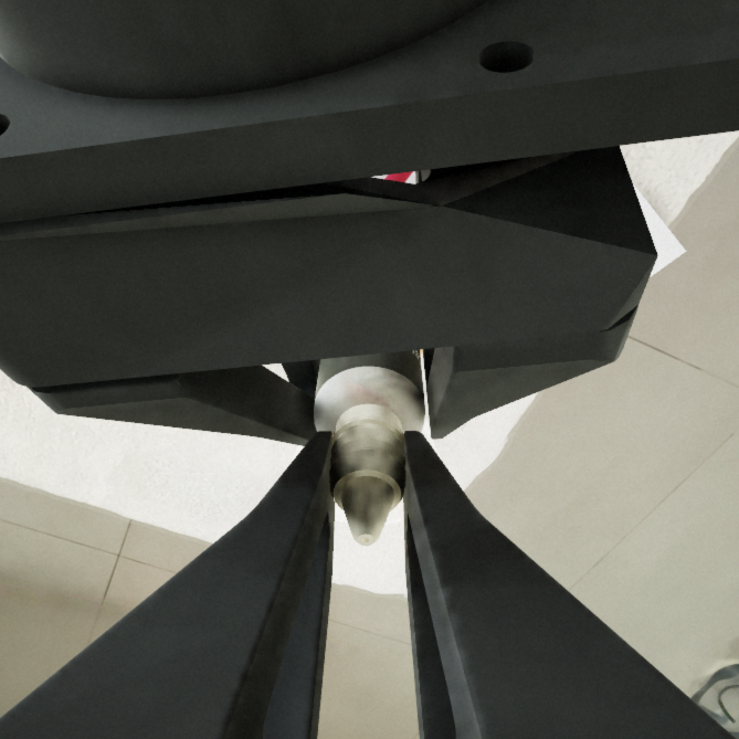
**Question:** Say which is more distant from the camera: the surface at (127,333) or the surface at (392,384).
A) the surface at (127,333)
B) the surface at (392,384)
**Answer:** B

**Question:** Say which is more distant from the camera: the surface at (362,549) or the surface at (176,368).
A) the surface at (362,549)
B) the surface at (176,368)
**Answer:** A

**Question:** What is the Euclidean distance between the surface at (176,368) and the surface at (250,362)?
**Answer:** 0.8 cm

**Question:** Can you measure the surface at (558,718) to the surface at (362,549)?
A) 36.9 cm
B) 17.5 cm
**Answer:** A

